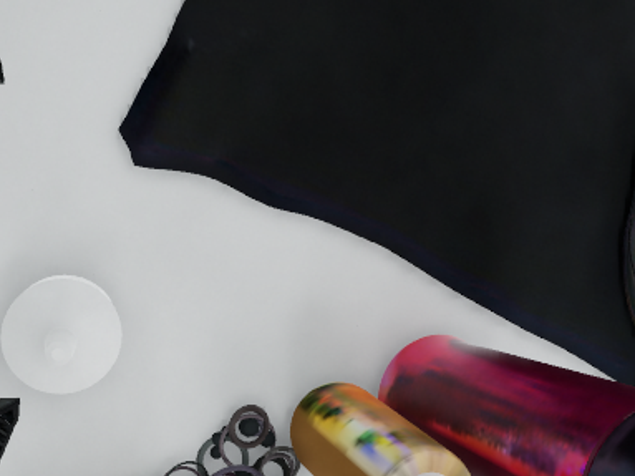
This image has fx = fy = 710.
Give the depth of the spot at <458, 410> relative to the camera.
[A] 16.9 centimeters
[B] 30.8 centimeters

B

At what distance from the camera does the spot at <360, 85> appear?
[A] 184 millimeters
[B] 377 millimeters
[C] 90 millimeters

B

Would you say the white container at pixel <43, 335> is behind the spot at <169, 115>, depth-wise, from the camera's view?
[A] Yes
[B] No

B

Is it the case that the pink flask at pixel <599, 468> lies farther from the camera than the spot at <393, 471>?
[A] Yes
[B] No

B

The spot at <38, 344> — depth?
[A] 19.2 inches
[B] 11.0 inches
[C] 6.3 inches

B

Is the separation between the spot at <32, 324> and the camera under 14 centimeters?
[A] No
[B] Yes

A

